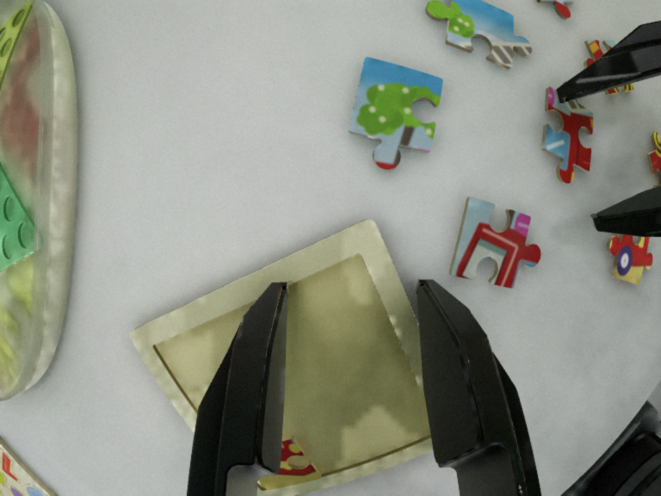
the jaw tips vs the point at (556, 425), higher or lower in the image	higher
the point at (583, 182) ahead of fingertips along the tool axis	4cm
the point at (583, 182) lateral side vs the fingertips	right
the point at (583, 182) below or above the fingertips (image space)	above
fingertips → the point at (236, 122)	7cm
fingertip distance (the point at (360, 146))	5cm
